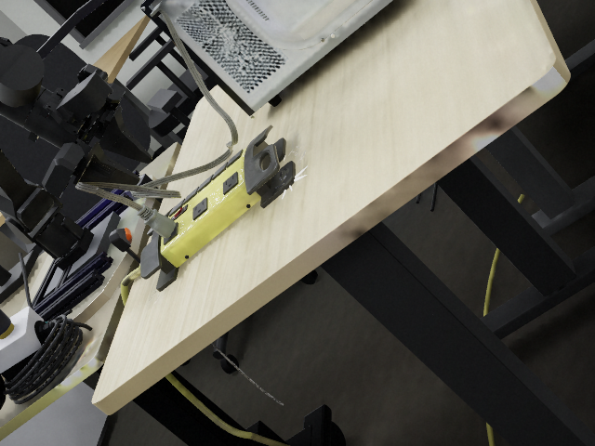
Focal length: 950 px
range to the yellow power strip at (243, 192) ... 4.0 feet.
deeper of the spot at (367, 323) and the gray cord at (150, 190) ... The spot at (367, 323).
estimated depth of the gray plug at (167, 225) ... 4.2 feet.
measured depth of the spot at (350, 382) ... 7.9 feet.
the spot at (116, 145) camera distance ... 4.1 feet.
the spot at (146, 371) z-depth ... 3.7 feet.
